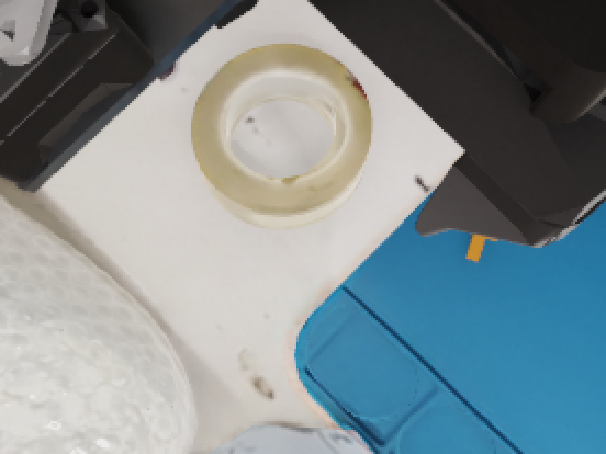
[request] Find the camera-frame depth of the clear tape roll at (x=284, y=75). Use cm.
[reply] 29.2
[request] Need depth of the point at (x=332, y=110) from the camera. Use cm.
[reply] 29.0
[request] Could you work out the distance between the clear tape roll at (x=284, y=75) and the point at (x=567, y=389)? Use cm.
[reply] 14.1
